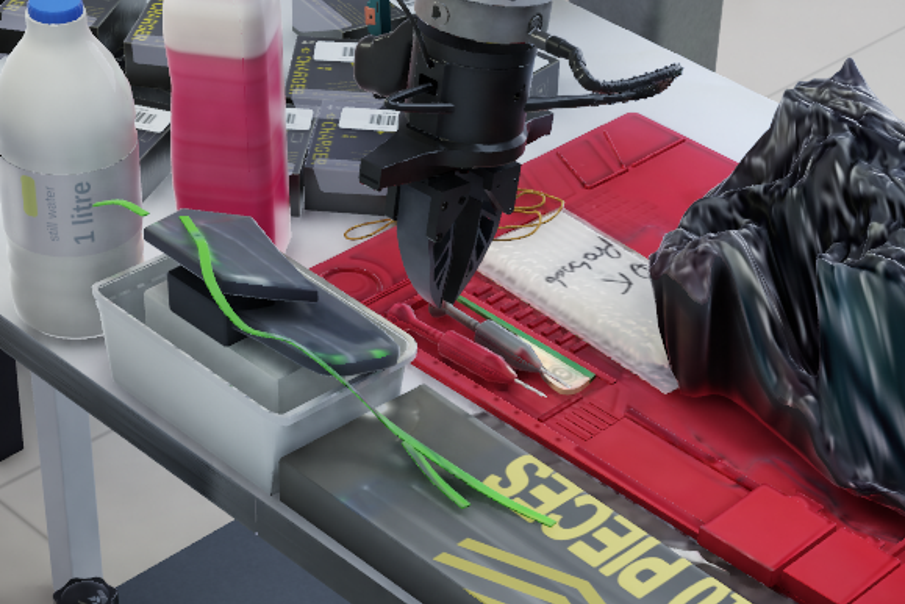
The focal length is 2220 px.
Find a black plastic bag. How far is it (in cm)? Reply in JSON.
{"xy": [835, 205], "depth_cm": 129.0}
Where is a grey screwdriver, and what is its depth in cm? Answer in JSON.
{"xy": [521, 354], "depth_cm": 131.3}
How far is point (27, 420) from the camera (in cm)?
261.5
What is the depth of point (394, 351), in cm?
120.7
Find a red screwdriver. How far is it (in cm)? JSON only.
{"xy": [479, 355], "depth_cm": 130.7}
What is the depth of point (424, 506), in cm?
117.4
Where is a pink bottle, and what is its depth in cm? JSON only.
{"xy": [224, 24], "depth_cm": 126.7}
